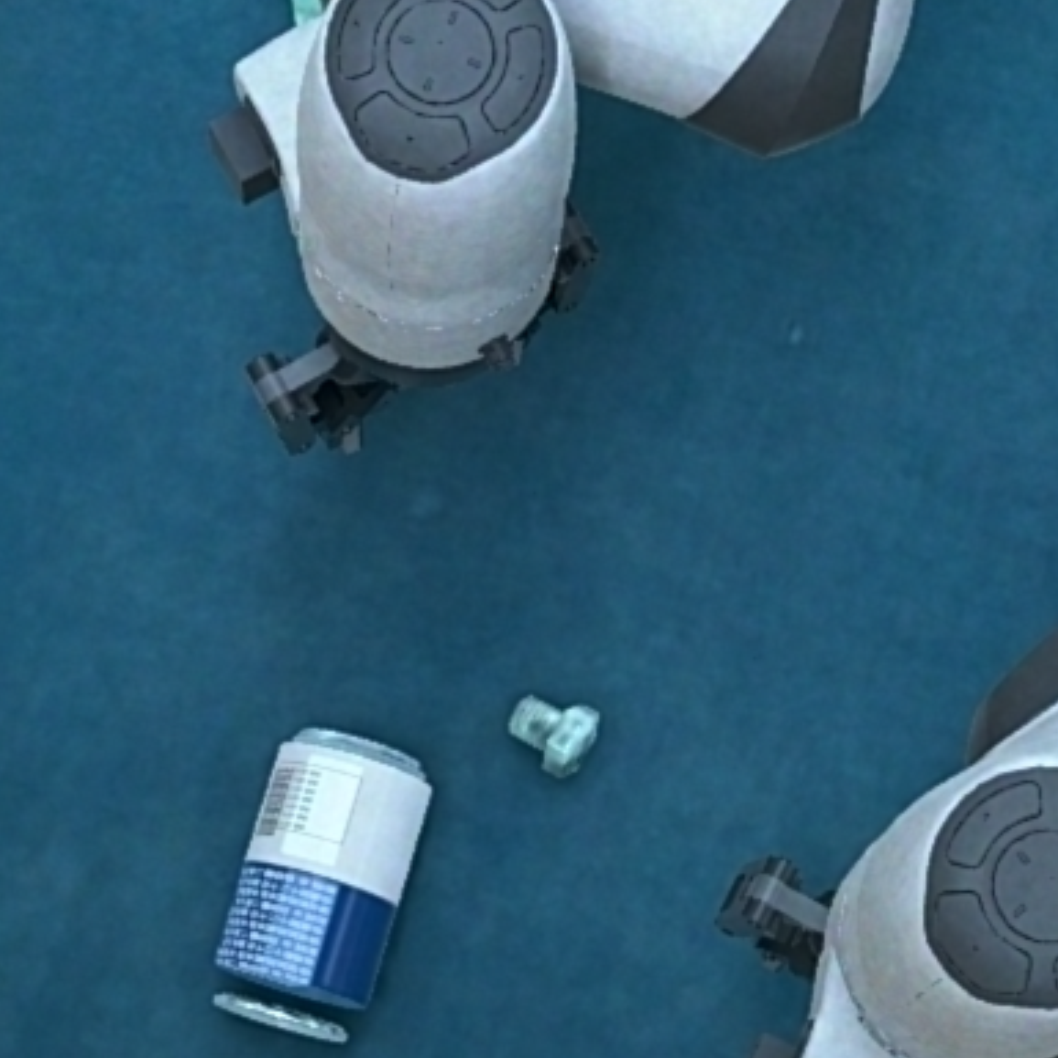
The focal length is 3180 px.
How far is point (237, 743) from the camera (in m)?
1.32
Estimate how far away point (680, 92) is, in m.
1.01
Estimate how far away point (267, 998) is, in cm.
128.7
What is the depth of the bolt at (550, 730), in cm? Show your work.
Physical size ≈ 3.4 cm
Edges: (514, 712), (587, 749)
Apparent size = sqrt((587 - 514)^2 + (749 - 712)^2) = 82 px
Depth = focal length * physical size / apparent size = 3180 * 3.4 / 82 = 131.9 cm
